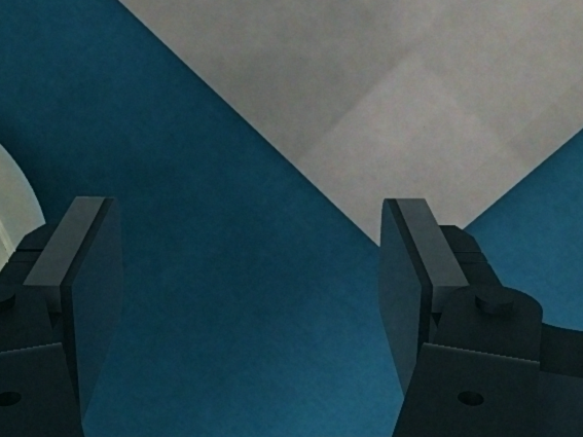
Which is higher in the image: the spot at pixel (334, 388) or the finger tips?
the finger tips
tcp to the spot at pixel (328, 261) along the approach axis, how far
~11.3 cm
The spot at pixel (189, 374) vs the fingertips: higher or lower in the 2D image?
lower
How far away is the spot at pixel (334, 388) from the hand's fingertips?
~15.2 cm
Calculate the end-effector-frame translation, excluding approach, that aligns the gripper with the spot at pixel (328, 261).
right by 2.2 cm, down by 5.3 cm
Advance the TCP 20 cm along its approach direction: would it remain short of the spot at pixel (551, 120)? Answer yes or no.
no
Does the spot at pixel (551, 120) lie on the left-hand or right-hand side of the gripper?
right
